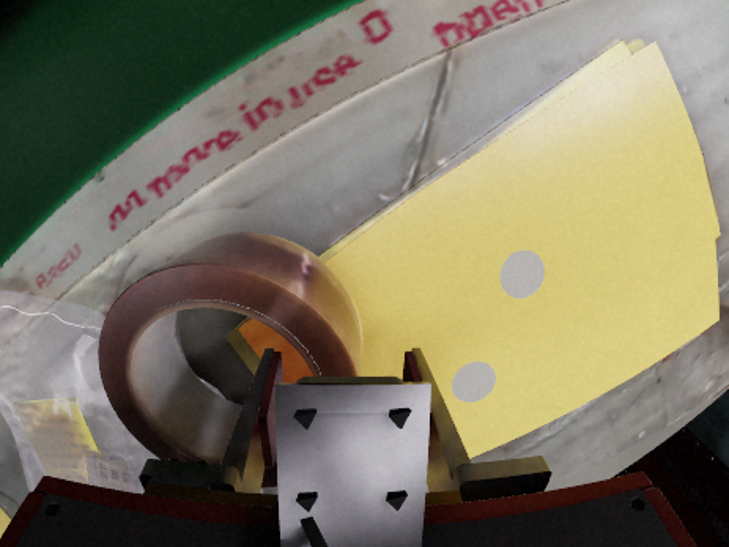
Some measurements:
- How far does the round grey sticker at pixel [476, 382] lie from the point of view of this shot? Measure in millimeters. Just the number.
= 213
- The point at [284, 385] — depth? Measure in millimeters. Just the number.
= 68
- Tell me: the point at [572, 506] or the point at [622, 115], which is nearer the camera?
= point at [572, 506]
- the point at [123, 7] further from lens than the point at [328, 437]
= Yes
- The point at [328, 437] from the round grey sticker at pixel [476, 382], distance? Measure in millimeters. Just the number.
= 161
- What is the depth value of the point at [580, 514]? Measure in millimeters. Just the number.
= 76
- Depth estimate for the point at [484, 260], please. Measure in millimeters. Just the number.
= 197
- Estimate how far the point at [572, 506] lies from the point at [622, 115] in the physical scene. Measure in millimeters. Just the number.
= 193
